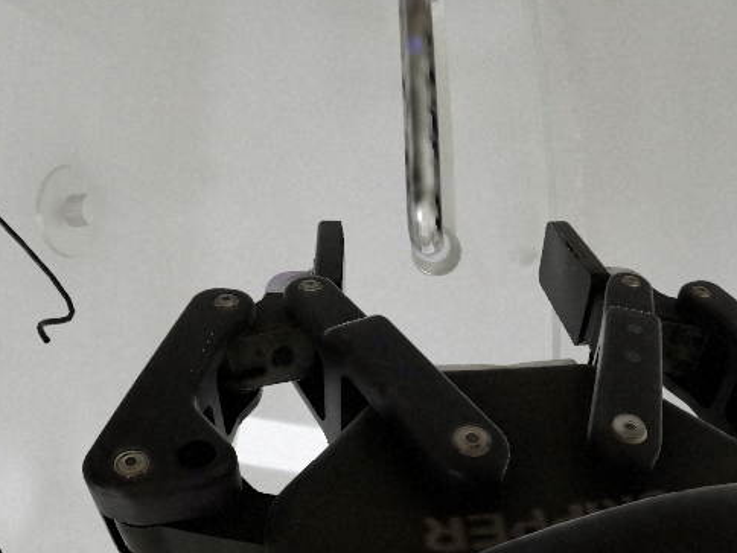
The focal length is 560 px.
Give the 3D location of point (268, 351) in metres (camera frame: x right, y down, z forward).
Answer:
(-0.021, 0.016, 0.118)

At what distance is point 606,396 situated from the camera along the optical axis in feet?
0.274

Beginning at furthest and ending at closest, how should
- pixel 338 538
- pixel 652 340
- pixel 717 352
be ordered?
pixel 717 352, pixel 652 340, pixel 338 538

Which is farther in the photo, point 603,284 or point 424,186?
point 424,186

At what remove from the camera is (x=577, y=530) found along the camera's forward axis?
1.65 inches

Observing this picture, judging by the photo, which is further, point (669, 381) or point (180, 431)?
point (669, 381)

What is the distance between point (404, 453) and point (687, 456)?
47mm

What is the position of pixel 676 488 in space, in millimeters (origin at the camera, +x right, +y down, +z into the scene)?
(47, 33, 72)

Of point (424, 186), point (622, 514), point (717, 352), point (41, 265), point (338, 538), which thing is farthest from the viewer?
point (41, 265)

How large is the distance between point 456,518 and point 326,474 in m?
0.020

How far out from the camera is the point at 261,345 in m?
0.116

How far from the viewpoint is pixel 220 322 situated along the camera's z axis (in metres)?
0.108

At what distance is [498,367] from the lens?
0.102 m

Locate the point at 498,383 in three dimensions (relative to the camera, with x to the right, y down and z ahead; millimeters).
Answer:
(23, 19, 97)

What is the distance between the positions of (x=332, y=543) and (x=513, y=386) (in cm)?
4.5

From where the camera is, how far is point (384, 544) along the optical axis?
0.067 meters

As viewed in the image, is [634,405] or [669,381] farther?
[669,381]

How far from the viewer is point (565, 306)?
0.149 metres

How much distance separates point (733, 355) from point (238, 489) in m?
0.105

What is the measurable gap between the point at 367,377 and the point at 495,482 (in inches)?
1.06

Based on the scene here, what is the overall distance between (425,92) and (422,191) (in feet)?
0.192

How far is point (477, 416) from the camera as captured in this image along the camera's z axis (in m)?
0.079

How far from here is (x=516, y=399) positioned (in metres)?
0.093
